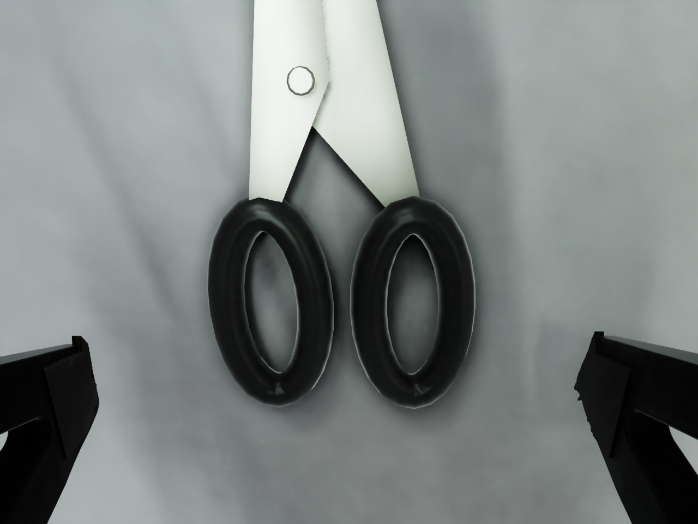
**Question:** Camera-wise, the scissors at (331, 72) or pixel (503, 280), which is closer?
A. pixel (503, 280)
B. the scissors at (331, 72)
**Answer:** B.

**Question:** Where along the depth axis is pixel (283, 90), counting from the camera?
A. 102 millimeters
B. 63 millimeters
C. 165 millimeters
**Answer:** A.

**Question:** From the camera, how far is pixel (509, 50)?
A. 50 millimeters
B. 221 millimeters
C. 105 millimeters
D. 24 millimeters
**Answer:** C.

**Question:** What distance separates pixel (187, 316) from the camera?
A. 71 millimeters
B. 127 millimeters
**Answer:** B.

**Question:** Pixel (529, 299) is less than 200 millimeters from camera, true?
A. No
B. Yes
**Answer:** B.

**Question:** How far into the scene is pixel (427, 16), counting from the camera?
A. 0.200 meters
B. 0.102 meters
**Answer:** B.

